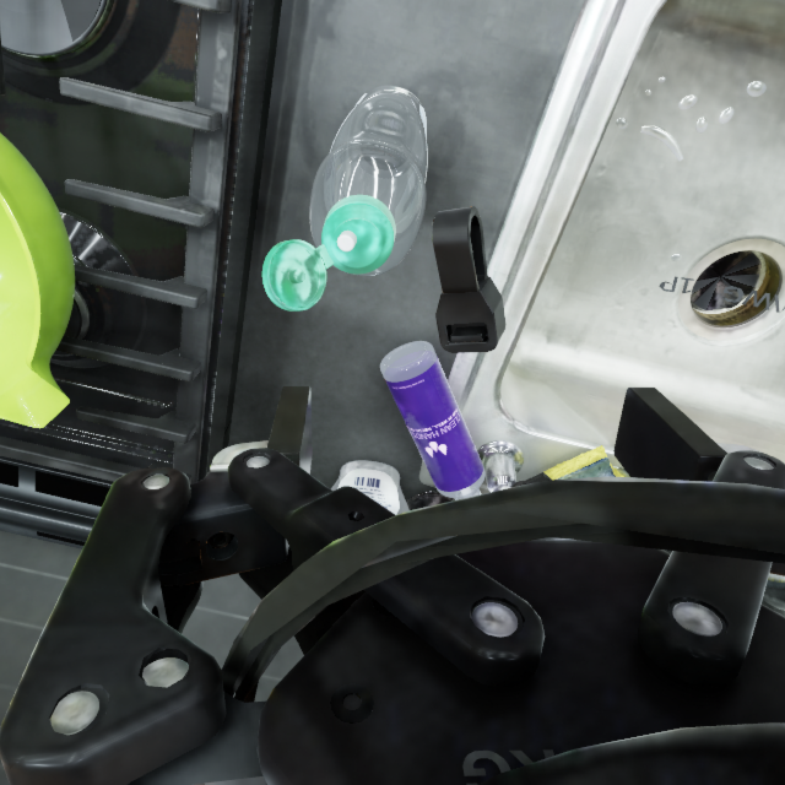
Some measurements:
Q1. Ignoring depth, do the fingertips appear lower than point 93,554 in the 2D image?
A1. no

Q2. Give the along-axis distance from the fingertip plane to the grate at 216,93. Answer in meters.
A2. 0.228

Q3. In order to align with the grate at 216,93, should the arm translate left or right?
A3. left

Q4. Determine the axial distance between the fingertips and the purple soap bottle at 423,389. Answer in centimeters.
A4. 28.3

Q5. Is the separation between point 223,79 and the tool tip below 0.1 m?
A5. no

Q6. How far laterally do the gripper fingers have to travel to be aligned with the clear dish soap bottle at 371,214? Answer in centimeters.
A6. left 2.3

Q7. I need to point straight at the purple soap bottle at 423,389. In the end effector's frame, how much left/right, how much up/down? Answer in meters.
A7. right 0.027, down 0.128

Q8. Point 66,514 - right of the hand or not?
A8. no

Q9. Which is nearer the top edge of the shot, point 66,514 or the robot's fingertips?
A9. the robot's fingertips

